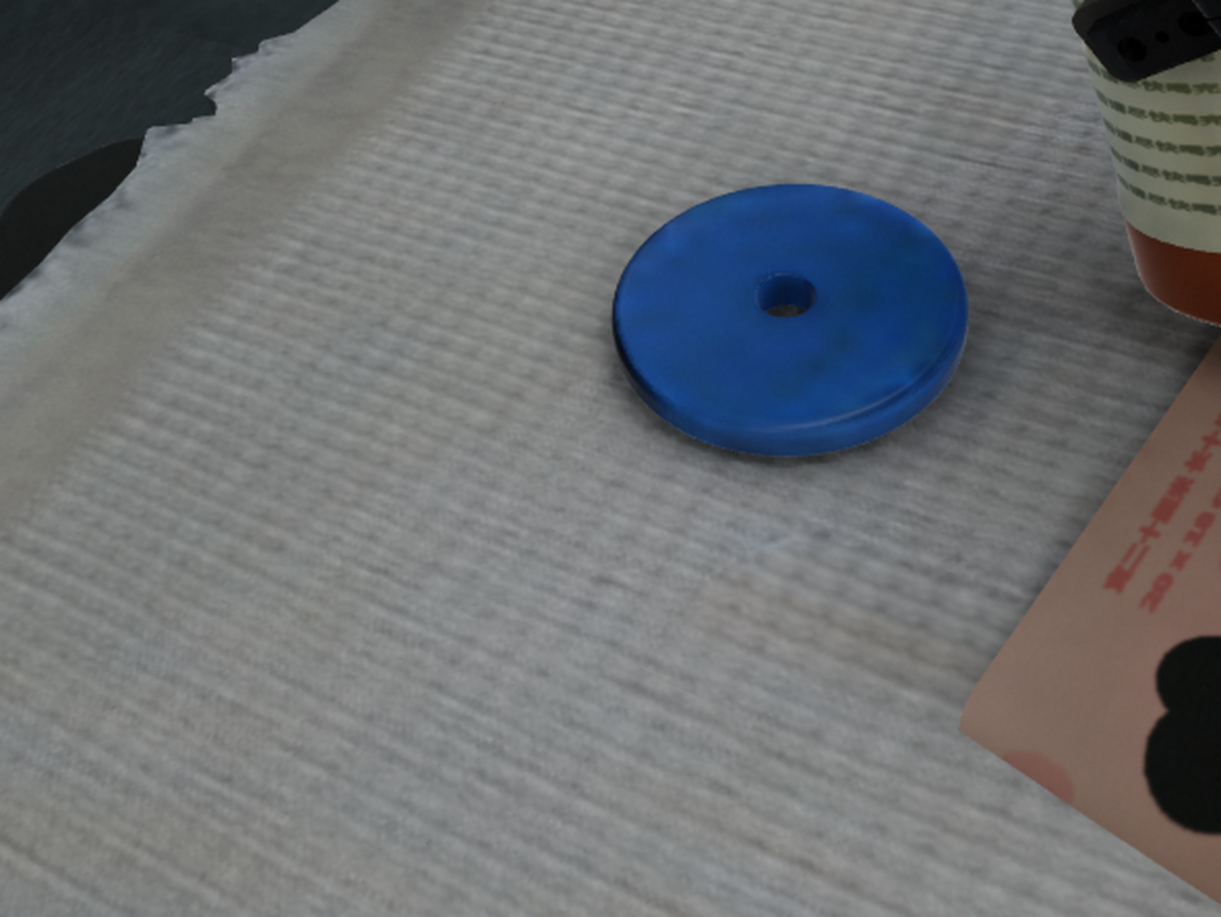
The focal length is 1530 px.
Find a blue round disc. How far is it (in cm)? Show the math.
Pixel: (677, 355)
Edge pixels: (610, 320), (968, 320)
Size in the image = 968 - 610 = 358 px
True size ≈ 10.4 cm
Distance from the camera = focal length * true size / size in the image = 1530 * 10.4 / 358 = 44.4 cm
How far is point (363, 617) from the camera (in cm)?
42.3
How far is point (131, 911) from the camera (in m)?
0.375
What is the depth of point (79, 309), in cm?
53.2
